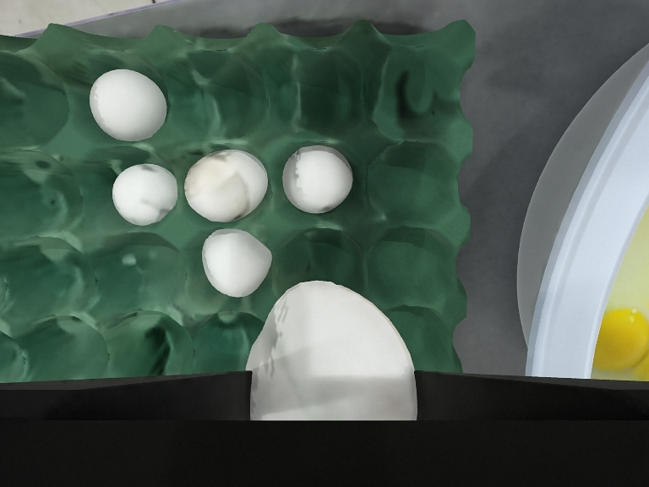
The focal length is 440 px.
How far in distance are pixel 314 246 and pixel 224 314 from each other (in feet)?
0.248

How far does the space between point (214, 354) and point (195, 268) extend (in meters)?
0.059

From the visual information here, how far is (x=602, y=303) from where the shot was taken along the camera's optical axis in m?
0.150

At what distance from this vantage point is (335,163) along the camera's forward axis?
25.1 centimetres

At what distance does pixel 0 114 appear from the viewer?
0.253m

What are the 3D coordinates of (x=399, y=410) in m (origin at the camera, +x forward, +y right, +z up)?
(0.092, 0.015, -0.035)

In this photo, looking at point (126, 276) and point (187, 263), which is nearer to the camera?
point (187, 263)

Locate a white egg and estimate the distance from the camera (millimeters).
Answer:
(318,183), 248 millimeters

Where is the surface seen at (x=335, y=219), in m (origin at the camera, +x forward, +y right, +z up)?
(0.262, 0.006, 0.014)

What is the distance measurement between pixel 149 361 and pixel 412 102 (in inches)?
9.28

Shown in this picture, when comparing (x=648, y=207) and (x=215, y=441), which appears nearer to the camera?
(x=215, y=441)

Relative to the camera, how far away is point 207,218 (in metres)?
0.257

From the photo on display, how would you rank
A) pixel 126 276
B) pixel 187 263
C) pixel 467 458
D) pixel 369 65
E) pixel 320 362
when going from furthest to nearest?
pixel 126 276 → pixel 187 263 → pixel 369 65 → pixel 320 362 → pixel 467 458

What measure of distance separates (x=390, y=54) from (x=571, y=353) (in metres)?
0.169

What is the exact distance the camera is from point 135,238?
0.277 metres

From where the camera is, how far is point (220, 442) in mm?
30

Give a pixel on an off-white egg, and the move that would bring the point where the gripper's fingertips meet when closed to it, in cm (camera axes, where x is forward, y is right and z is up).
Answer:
(208, 183), offset (13.2, -6.5, 7.1)

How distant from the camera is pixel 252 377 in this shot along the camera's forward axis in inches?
4.12

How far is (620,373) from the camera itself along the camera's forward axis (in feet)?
1.038
